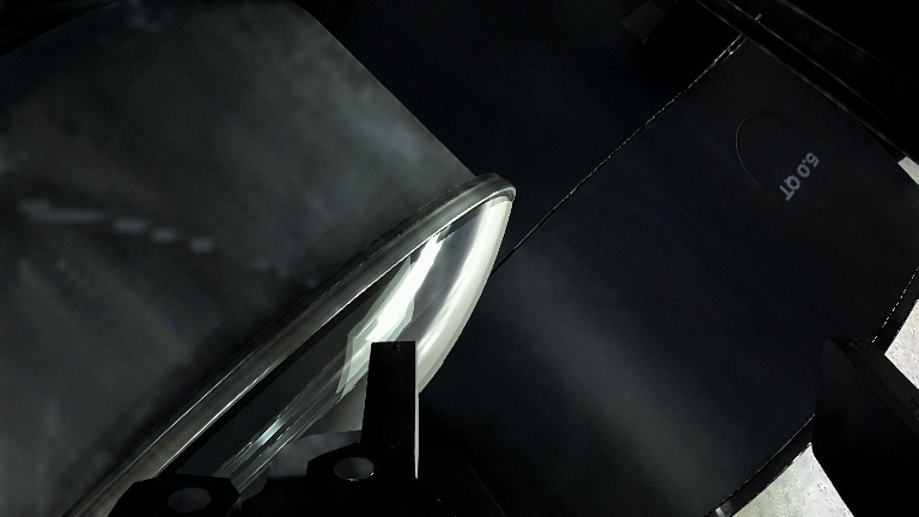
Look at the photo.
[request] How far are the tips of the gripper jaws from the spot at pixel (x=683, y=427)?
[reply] Approximately 236 mm.
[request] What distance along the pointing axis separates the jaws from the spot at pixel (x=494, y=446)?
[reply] It's 241 mm.
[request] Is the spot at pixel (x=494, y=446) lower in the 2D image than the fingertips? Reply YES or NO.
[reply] YES.
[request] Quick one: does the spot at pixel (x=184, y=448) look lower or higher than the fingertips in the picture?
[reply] The spot at pixel (x=184, y=448) is lower in the picture.
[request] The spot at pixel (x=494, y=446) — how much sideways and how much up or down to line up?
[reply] Slide 3 mm to the left and 153 mm down.
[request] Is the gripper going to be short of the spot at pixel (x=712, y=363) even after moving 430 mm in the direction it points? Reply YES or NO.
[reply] NO
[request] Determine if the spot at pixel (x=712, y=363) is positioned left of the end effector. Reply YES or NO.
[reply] NO
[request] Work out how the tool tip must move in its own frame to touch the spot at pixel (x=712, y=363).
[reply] Using the gripper's own axes, the move from the fingertips to the spot at pixel (x=712, y=363) is 78 mm to the right, 92 mm down and 198 mm forward.
